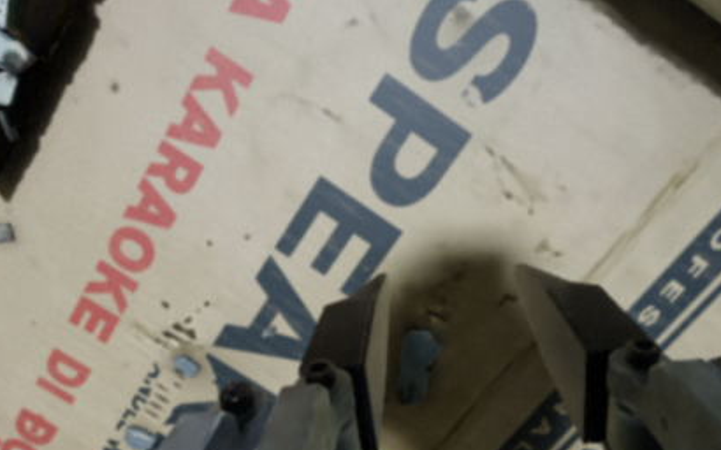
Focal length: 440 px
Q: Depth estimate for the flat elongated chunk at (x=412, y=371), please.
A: 8.6 inches
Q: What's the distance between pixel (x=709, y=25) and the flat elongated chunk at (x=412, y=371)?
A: 7.9 inches
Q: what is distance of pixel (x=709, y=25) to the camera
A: 6.7 inches
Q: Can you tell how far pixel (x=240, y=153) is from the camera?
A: 8.4 inches
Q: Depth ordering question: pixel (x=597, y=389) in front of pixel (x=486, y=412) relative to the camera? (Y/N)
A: Y
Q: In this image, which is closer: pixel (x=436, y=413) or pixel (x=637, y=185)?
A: pixel (x=637, y=185)
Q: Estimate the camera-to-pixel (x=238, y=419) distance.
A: 2.7 inches
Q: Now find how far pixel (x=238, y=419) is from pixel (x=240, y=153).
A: 6.3 inches
